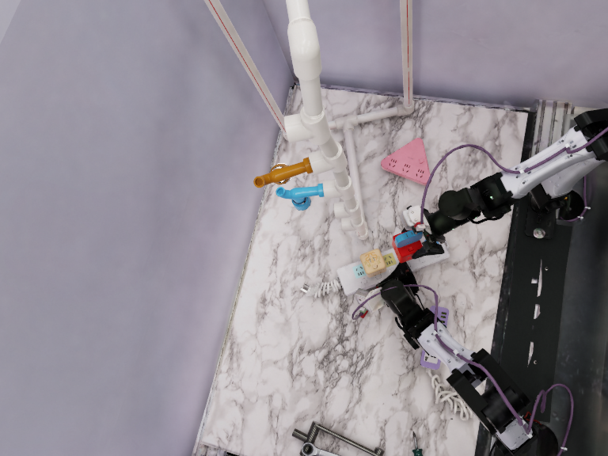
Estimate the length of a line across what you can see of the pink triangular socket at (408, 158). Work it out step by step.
Actual size ≈ 12.0 cm
Opposite edges: (402, 176), (417, 137)
Apparent size = sqrt((417 - 402)^2 + (176 - 137)^2) = 42 px
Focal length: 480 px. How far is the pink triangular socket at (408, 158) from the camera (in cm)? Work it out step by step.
Distance = focal length * actual size / apparent size = 480 * 12.0 / 42 = 137.1 cm
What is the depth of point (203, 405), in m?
1.334
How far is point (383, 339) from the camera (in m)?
1.294
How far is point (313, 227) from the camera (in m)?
1.417
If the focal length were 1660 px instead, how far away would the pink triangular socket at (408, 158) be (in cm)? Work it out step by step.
Distance = focal length * actual size / apparent size = 1660 * 12.0 / 42 = 474.3 cm
